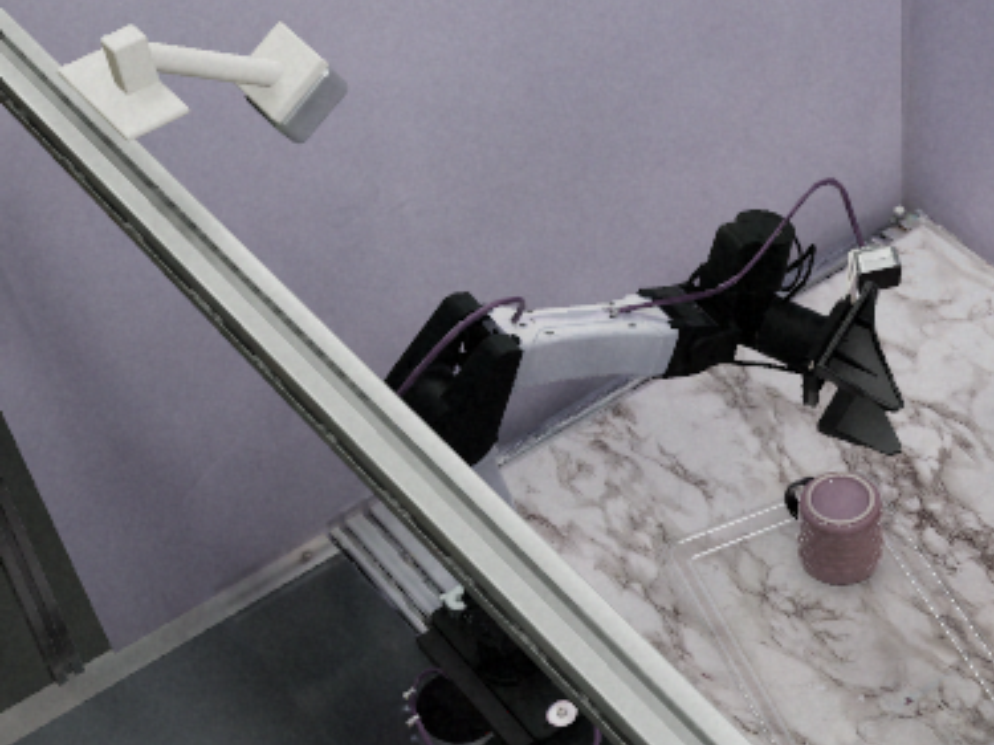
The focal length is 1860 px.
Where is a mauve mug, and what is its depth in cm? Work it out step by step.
Location: (854, 534)
Opposite edges: (827, 472), (850, 585)
Size in pixels = sqrt((850 - 827)**2 + (585 - 472)**2) = 115 px
Actual size ~ 11.9 cm
Depth = focal length * actual size / size in pixels = 1860 * 11.9 / 115 = 192.5 cm
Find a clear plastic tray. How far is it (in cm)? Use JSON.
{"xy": [849, 727], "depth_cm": 179.6}
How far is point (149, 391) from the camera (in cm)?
176.4
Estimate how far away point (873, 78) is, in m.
2.21
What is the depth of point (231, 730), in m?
1.84
